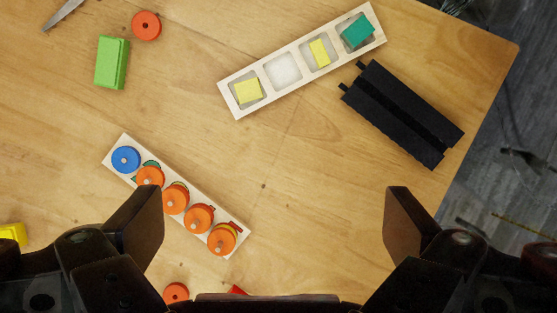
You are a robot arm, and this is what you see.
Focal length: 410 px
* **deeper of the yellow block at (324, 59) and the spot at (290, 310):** yellow block at (324, 59)
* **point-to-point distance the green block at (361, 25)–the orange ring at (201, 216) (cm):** 31
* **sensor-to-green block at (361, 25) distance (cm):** 48
